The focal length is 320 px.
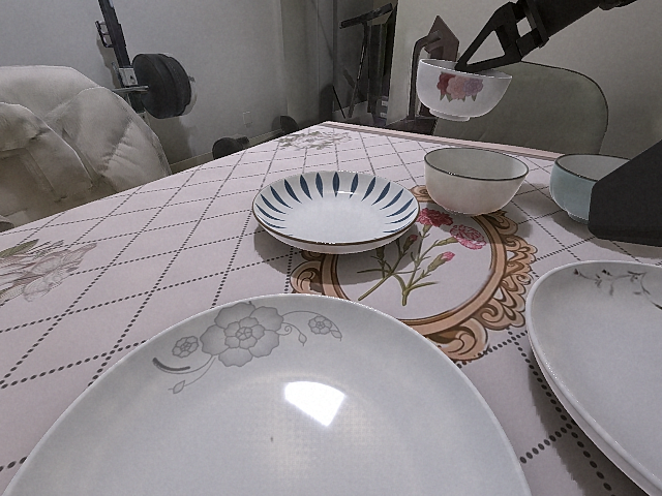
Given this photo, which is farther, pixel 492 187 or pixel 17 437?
pixel 492 187

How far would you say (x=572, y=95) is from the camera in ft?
2.44

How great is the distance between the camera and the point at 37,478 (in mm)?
133

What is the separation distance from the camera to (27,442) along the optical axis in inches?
6.81

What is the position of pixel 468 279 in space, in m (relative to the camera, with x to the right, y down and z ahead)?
(0.125, 0.029, 0.291)

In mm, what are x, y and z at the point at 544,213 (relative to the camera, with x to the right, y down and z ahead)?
(270, -44, 402)

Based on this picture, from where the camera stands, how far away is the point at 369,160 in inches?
22.38

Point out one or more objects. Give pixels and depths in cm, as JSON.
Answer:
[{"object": "white plate", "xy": [337, 195], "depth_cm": 42.0}, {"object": "white bowl", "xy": [444, 87], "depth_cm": 37.6}]

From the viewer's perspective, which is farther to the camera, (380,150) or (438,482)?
(380,150)

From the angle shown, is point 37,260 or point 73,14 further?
point 73,14

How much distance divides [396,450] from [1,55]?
2.12 m

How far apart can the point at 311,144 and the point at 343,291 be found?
0.45 m

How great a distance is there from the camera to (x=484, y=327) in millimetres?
244

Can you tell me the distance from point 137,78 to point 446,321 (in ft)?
7.09

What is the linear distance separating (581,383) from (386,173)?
0.39 m

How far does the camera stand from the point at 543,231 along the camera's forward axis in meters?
0.36

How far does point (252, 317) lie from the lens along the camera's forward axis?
0.22 meters

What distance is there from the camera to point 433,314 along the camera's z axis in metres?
0.25
